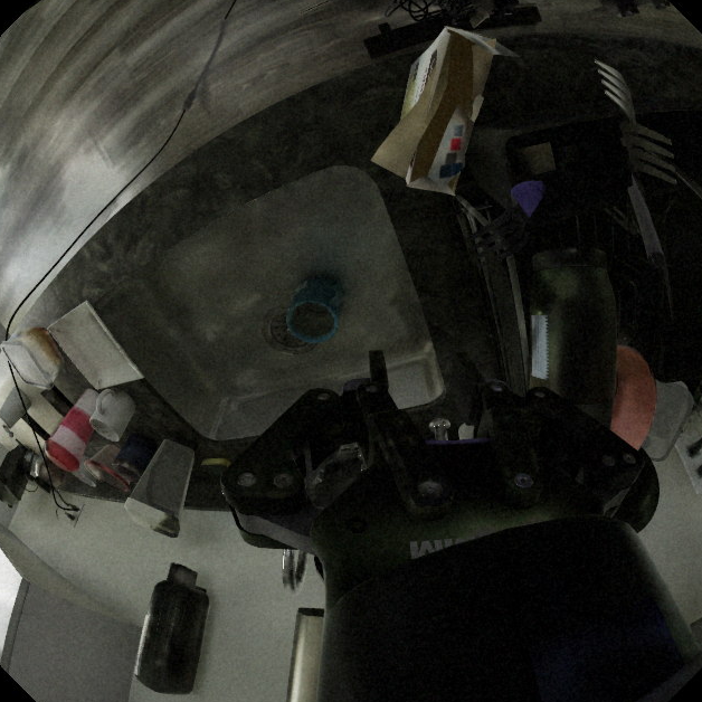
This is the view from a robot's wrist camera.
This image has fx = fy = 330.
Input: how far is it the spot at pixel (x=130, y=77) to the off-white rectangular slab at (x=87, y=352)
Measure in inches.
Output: 44.0 inches
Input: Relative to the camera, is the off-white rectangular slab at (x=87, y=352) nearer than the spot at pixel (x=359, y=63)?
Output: Yes
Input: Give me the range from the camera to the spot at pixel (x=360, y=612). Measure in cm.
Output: 4.0 centimeters
